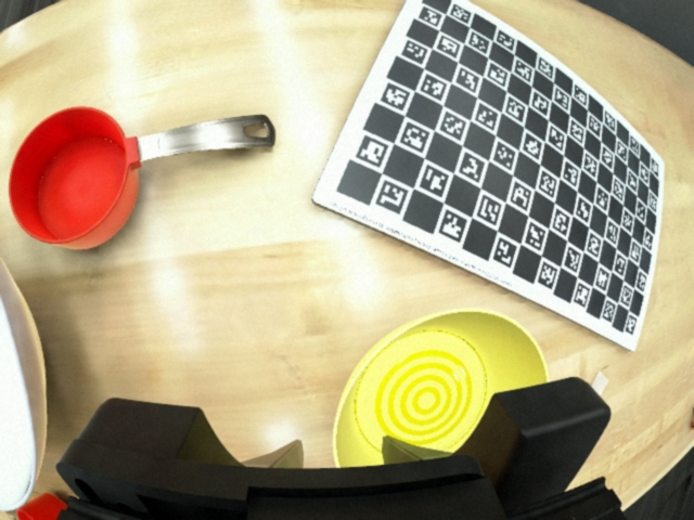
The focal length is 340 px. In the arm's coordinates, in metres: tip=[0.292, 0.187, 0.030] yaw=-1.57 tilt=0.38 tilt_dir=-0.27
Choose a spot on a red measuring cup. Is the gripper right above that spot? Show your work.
Red measuring cup: pixel (91, 158)
Going straight down, the gripper lands at: (339, 435)
Error right in the image ≈ -0.140 m
Error up in the image ≈ 0.151 m
Image right, in the arm's axes = (cos(yaw), sin(yaw)) = (cos(-1.57), sin(-1.57)) = (0.001, -1.000)
Image up, in the arm's axes = (-sin(yaw), cos(yaw)) = (1.000, 0.001)
Move = error right × image right + error up × image up = -0.140 × (0.001, -1.000) + 0.151 × (1.000, 0.001) = (0.151, 0.140) m
Target = tip + move = (0.292, 0.187) + (0.151, 0.140) = (0.443, 0.327) m
Length of the move = √(0.151² + 0.140²) = 0.206 m
Lined up (within 0.02 m)? 0.206 ≥ 0.02, so no
